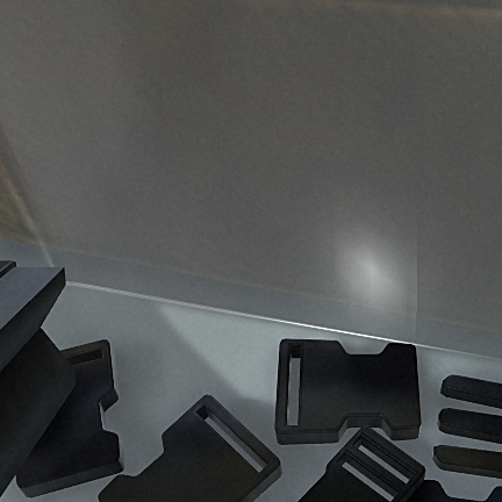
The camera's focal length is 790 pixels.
Distance from the jaw tips to the black buckle seen at x=189, y=447 along the approach axis?
A) 32.9 centimetres
B) 69.4 centimetres
C) 15.6 centimetres

C) 15.6 centimetres

Give me the fingertip distance to the spot at pixel x=404, y=368.
A) 85.8 centimetres
B) 21.1 centimetres
C) 42.6 centimetres
D) 173.0 centimetres

B) 21.1 centimetres

Given the gripper's current pointing direction, how far ahead of the fingertips is the spot at pixel x=226, y=466?
A) 8.9 centimetres
B) 25.0 centimetres
C) 5.3 centimetres
D) 14.9 centimetres

D) 14.9 centimetres

Estimate the left/right move needed to align the gripper with the black buckle seen at x=189, y=447.
A) 5.3 centimetres to the left
B) 5.3 centimetres to the right

A) 5.3 centimetres to the left

